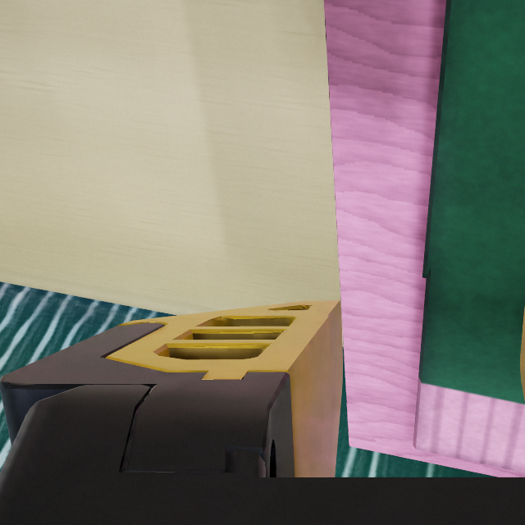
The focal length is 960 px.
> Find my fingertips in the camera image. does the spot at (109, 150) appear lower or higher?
The spot at (109, 150) is higher in the camera image.
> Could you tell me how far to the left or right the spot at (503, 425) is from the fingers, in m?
That's 0.024 metres right.
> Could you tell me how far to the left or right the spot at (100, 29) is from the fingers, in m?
That's 0.092 metres left.
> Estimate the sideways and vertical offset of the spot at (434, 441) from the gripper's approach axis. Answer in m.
It's 0.007 metres right and 0.082 metres down.
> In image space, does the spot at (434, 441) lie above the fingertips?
No.
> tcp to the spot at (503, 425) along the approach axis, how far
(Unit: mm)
Approx. 77 millimetres.
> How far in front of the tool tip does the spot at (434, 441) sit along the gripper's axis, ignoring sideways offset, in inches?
Close to 3.4 inches.
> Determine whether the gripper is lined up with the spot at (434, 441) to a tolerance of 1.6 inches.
no
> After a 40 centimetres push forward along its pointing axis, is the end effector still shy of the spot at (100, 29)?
no
